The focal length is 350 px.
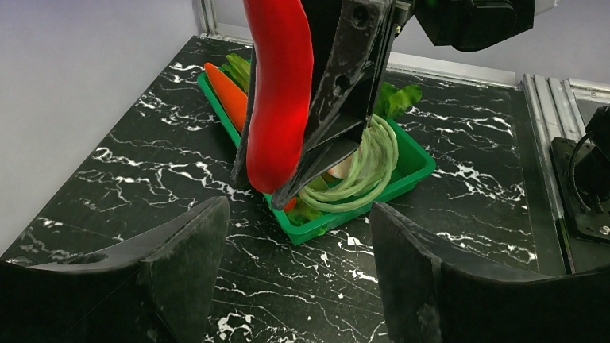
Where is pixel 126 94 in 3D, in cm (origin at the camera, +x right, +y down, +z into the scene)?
(-34.2, -14.9, 66.7)

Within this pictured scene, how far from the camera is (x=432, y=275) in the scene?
8.3 cm

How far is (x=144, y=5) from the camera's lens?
2.184 feet

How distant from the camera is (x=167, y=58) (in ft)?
2.54

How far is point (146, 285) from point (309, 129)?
12.7cm

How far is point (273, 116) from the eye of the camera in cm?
15.7

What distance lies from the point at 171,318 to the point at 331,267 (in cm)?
39.3

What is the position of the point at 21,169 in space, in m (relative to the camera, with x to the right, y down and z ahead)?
(-0.394, -0.003, 0.483)

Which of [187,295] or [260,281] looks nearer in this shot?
[187,295]

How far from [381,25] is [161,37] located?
2.279 feet

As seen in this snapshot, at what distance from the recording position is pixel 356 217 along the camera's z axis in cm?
51.8

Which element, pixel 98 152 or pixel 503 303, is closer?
pixel 503 303

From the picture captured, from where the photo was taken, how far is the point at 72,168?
0.57m

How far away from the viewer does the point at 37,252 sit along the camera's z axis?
46.5 centimetres

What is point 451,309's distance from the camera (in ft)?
0.26

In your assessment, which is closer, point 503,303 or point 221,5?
point 503,303

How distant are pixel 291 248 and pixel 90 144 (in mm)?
401
